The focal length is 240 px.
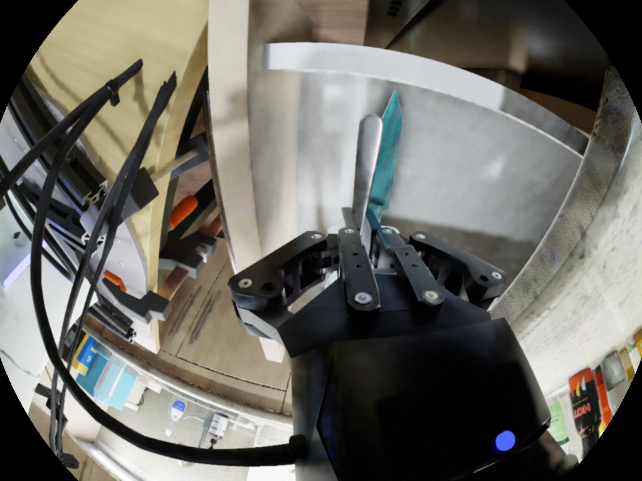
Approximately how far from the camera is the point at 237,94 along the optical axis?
0.246 ft

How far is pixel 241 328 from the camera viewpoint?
2.550 feet

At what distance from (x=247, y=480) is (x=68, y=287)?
123.4cm

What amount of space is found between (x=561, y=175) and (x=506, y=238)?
9.5 cm

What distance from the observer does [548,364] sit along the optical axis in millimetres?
119

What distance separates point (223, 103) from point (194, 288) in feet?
3.24

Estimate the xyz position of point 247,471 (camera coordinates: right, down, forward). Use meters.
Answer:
(-0.364, 1.144, 0.717)

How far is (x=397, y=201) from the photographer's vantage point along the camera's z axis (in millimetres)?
196

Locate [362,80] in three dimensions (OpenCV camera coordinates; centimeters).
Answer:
(2.9, -11.3, 13.8)

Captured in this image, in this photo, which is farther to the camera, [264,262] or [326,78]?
[326,78]

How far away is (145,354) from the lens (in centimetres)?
62.5

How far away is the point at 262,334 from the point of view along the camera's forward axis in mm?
94

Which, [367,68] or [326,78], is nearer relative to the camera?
[367,68]

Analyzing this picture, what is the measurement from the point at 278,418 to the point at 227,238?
2.006 ft

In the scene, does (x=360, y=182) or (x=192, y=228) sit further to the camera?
(x=192, y=228)

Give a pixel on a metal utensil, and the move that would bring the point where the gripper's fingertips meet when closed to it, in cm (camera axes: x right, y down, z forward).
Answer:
[367, 160], offset (0.1, -3.0, -4.5)

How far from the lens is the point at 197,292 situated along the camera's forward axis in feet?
2.87

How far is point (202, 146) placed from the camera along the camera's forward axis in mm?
141
